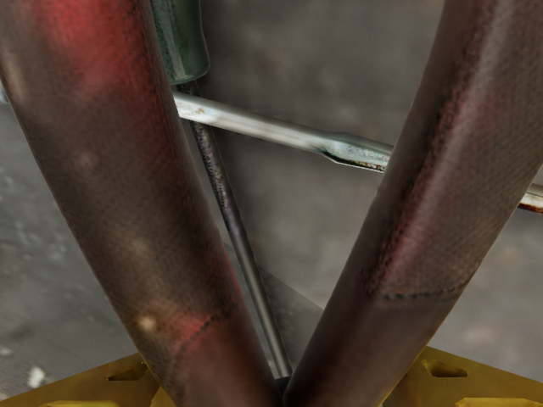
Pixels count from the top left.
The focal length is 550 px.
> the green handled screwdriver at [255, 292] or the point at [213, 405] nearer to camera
the point at [213, 405]
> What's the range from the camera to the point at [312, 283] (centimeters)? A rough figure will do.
17 centimeters
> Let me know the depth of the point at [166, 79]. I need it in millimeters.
64 millimeters
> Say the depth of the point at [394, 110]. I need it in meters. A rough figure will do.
0.14 meters
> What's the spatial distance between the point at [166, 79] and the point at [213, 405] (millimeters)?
44 millimeters
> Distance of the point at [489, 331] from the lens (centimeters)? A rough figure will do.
18 centimeters
